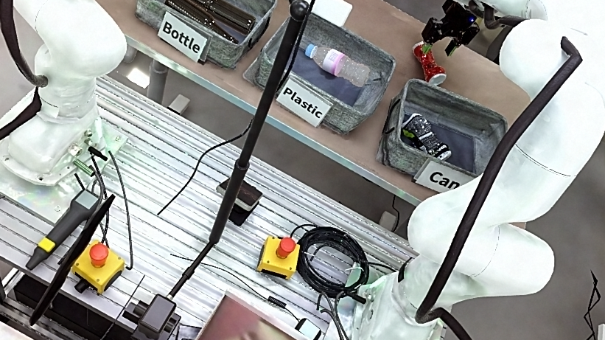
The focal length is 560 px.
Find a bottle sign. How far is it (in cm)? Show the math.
Pixel: (191, 43)
Endpoints: (161, 23), (207, 50)
Size in the image = √((207 − 161)² + (50 − 23)²) = 53 px
True size ≈ 12.4 cm
Distance from the camera = focal length × true size ÷ size in the image = 560 × 12.4 ÷ 53 = 131.0 cm
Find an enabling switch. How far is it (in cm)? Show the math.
Pixel: (49, 245)
Endpoints: (31, 270), (92, 194)
Size in the image = √((92 − 31)² + (270 − 194)²) = 97 px
True size ≈ 18.5 cm
Distance from the camera = focal length × true size ÷ size in the image = 560 × 18.5 ÷ 97 = 106.8 cm
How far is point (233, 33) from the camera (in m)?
1.399
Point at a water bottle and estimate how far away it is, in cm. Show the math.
Pixel: (337, 59)
Endpoints: (311, 50), (368, 79)
Size in the image = √((368 − 311)² + (79 − 50)²) = 64 px
True size ≈ 15.7 cm
Distance from the camera = focal length × true size ÷ size in the image = 560 × 15.7 ÷ 64 = 137.4 cm
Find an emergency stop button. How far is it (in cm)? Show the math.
Pixel: (94, 257)
Endpoints: (78, 292), (111, 250)
Size in the image = √((111 − 78)² + (292 − 250)²) = 53 px
True size ≈ 9.8 cm
Distance from the camera = focal length × true size ÷ size in the image = 560 × 9.8 ÷ 53 = 103.5 cm
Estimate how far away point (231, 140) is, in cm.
95.2
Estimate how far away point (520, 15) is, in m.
1.010
